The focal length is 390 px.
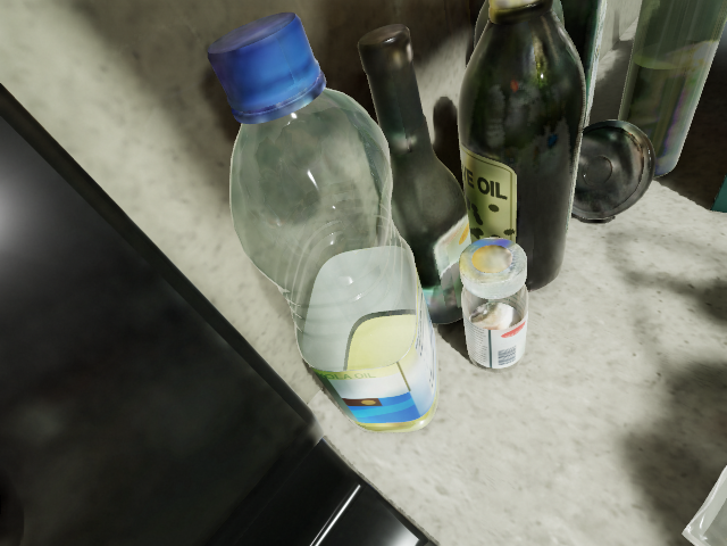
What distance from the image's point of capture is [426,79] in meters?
0.319

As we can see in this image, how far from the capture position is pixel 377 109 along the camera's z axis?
0.792ft

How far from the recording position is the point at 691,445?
25.3 centimetres

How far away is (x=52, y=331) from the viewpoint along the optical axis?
0.073 m

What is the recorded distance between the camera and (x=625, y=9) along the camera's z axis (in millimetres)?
612

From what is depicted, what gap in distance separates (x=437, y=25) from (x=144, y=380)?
1.080ft

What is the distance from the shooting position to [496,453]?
28.0 cm

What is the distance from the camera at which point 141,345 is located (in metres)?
0.083

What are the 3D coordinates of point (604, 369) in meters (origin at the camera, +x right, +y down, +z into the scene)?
(0.184, 0.073, 0.299)

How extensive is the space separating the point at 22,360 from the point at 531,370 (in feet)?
1.045

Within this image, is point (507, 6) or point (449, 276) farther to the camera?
point (449, 276)

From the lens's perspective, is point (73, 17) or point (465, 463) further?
point (465, 463)

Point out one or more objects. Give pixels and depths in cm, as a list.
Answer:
- plastic bottle [339,282]: 18.5 cm
- dark oil bottle [502,147]: 25.4 cm
- small spice jar [492,319]: 26.2 cm

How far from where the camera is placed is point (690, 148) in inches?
16.90

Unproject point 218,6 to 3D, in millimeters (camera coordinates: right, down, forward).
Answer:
(-70, -129, 189)

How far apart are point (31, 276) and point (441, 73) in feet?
1.099

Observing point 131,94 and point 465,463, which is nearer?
point 131,94

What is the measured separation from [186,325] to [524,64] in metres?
0.232
